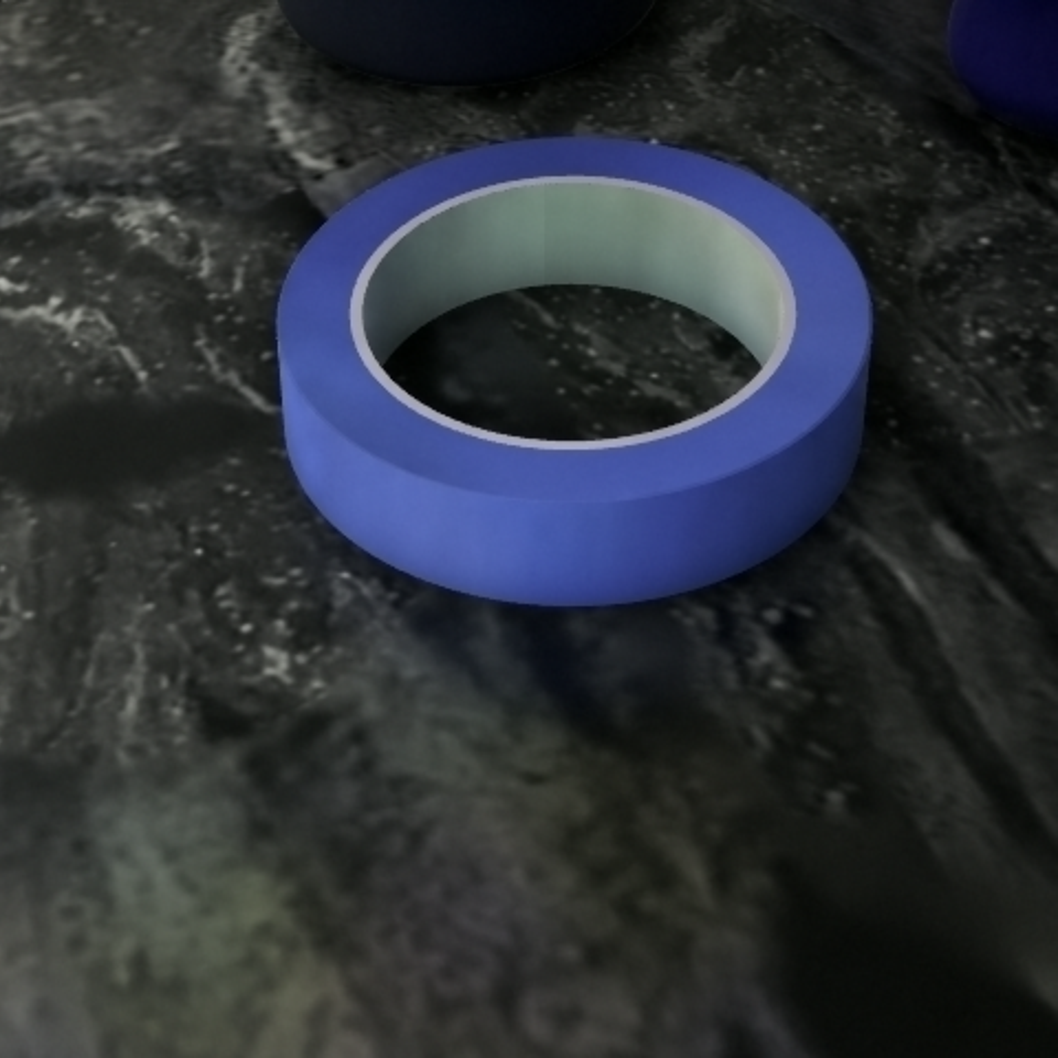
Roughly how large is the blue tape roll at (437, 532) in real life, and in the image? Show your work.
Physical span ≈ 10.2 cm
Opposite edges: (280, 371), (867, 371)
Apparent span = 867 - 280 = 587 px
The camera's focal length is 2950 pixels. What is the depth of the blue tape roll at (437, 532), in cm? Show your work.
Depth = focal length * physical span / apparent span = 2950 * 10.2 / 587 = 51.3 cm
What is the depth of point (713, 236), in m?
0.552
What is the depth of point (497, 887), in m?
0.464
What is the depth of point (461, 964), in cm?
45.3
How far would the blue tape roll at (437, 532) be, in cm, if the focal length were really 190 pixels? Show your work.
Depth = focal length * physical span / apparent span = 190 * 10.2 / 587 = 3.3 cm
